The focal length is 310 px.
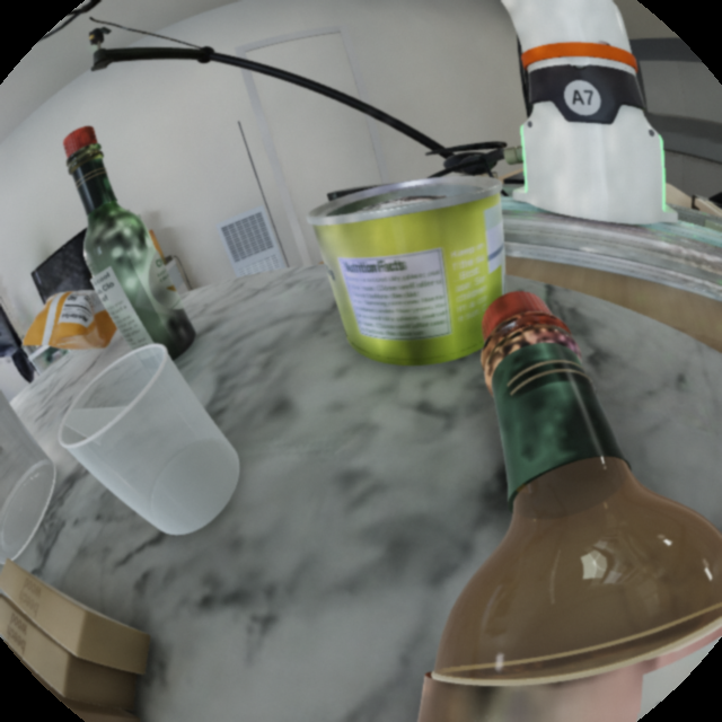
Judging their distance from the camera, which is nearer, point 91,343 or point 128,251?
point 128,251

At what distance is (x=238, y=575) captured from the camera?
0.228 ft

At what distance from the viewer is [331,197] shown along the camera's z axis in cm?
37.5

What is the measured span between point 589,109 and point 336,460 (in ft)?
0.984

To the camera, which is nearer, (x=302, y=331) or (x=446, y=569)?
(x=446, y=569)

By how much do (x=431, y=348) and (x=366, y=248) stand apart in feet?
0.149

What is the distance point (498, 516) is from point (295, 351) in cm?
12.2

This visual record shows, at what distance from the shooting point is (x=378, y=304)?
113 millimetres

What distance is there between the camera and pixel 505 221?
0.237 metres

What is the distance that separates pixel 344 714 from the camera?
36 millimetres

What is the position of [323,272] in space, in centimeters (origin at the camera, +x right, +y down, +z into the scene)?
(-3.1, -7.3, 25.0)

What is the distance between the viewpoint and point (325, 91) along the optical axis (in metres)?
0.503

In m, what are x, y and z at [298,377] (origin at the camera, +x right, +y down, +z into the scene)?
(-0.028, 0.007, 0.140)

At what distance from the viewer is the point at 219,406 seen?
13.6 centimetres

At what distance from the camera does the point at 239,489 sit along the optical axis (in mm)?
96

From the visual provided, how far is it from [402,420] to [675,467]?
0.094m

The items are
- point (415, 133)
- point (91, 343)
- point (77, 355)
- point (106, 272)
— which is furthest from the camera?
point (415, 133)

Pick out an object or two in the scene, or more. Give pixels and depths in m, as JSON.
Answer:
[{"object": "round container", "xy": [432, 261], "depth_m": 0.098}, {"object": "green bottle", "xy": [116, 244], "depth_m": 0.139}, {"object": "wooden block", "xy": [140, 637], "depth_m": 0.048}, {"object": "white measuring scoop", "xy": [172, 485], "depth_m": 0.072}, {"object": "snack packet", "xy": [64, 328], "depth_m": 0.207}]
